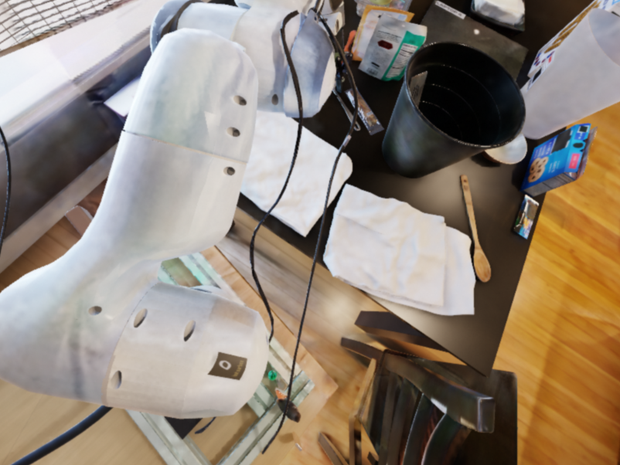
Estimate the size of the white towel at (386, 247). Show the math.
Physical size ≈ 37.9 cm
Edges: (330, 230), (474, 275)
Apparent size = √((474 - 330)² + (275 - 230)²) = 151 px
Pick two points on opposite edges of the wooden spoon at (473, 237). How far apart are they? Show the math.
Physical size ≈ 28.6 cm
Edges: (459, 180), (485, 281)
Apparent size = √((485 - 459)² + (281 - 180)²) = 104 px
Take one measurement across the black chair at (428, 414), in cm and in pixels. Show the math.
Physical size ≈ 54.7 cm
Edges: (349, 414), (517, 416)
Apparent size = √((517 - 349)² + (416 - 414)²) = 168 px
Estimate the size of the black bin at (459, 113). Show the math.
Physical size ≈ 26.4 cm
Edges: (422, 46), (465, 159)
Apparent size = √((465 - 422)² + (159 - 46)²) = 121 px
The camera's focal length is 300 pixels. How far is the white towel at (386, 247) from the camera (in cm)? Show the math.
Depth = focal length × physical size / apparent size = 300 × 37.9 / 151 = 75.3 cm
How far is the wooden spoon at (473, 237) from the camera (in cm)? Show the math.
Depth = focal length × physical size / apparent size = 300 × 28.6 / 104 = 82.5 cm
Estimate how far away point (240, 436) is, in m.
0.577
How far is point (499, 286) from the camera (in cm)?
77.7
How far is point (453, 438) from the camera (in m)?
0.429
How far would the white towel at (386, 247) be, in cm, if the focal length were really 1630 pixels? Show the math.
Depth = focal length × physical size / apparent size = 1630 × 37.9 / 151 = 409.1 cm
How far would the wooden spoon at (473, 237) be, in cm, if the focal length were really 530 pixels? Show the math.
Depth = focal length × physical size / apparent size = 530 × 28.6 / 104 = 145.8 cm
